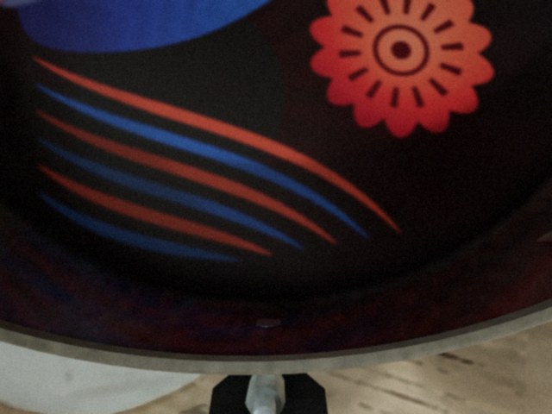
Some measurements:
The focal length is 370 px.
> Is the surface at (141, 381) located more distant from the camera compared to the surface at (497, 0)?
yes
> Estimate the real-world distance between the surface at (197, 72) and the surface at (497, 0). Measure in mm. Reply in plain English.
I get 130 mm.
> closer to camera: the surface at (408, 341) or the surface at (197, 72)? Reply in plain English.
It's the surface at (408, 341).
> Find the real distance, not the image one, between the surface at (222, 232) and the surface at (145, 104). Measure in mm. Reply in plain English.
Around 62 mm, point to point.
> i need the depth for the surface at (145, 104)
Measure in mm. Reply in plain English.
Estimated at 154 mm.
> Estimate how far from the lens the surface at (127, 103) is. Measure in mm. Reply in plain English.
154 mm from the camera.
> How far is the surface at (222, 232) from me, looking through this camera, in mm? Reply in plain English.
The depth is 148 mm.
